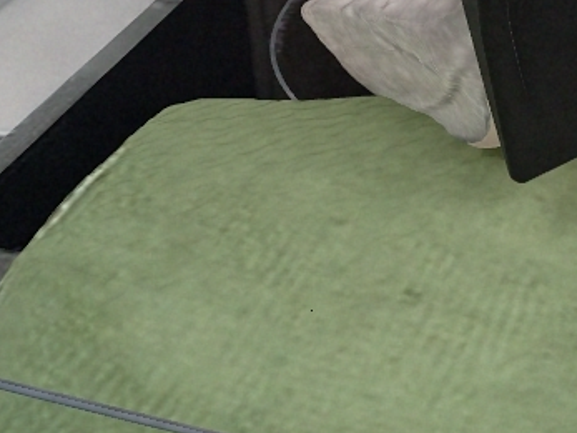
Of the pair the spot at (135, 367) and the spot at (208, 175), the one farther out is the spot at (208, 175).
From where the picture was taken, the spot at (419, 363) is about 19.9 cm away.
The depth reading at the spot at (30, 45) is 31.4 cm.
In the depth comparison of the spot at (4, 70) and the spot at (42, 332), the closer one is the spot at (42, 332).
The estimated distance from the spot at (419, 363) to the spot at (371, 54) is 6.8 cm.
